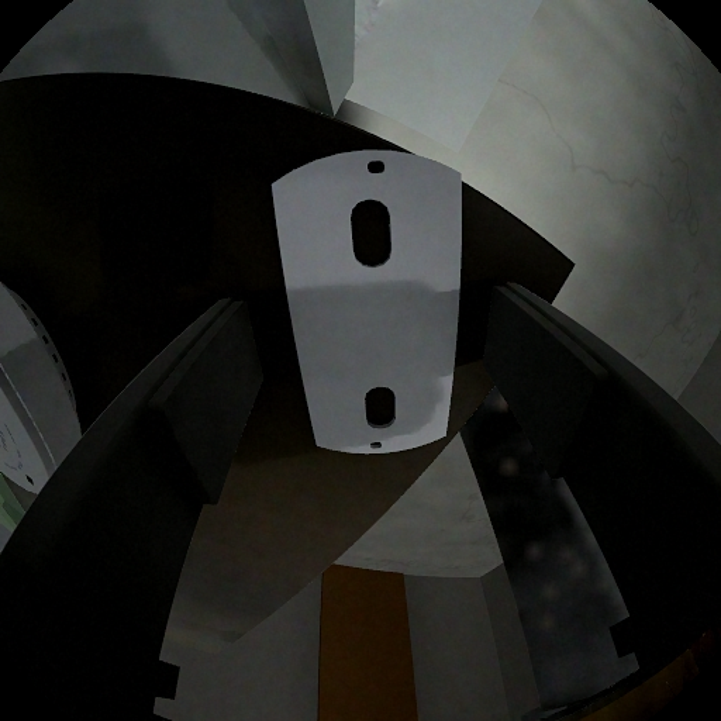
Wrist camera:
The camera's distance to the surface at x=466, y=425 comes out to 472 millimetres.
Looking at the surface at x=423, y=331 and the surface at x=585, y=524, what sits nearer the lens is the surface at x=423, y=331.
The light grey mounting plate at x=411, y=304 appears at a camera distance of 77 millimetres.
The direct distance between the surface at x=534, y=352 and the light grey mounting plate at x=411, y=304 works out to 33 millimetres.
